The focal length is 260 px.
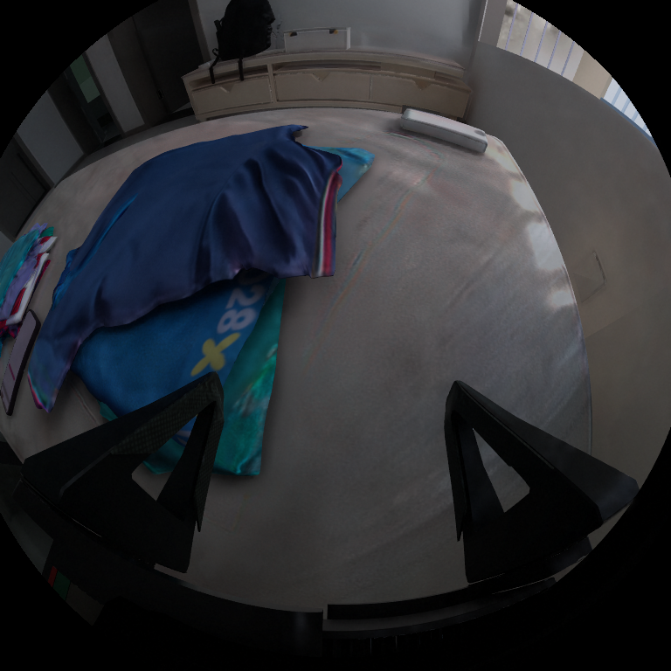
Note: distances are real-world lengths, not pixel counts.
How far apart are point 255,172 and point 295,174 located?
43 millimetres

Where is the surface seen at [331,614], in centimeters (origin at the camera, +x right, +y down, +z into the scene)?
(-0.1, 7.6, 4.2)

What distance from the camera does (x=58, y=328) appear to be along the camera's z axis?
156 mm

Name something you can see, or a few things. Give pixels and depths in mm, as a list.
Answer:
- dark blue shirt (152,253): 183 mm
- white rounded box (418,118): 304 mm
- backpack (261,48): 833 mm

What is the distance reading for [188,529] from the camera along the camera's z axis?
0.065m

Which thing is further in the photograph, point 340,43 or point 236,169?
point 340,43

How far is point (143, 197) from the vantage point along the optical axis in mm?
223

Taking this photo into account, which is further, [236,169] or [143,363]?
[236,169]

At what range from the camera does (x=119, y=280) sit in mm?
173

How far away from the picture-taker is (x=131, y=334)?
169 millimetres

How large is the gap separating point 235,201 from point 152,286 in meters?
0.101

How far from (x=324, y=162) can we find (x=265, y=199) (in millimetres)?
77

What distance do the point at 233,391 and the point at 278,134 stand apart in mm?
280

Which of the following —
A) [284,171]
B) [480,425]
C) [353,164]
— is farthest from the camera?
[353,164]

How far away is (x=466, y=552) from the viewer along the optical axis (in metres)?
0.064

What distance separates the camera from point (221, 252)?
0.571 ft

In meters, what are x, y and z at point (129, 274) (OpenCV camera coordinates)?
(-0.181, -0.053, 0.175)

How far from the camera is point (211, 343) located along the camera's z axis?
168mm
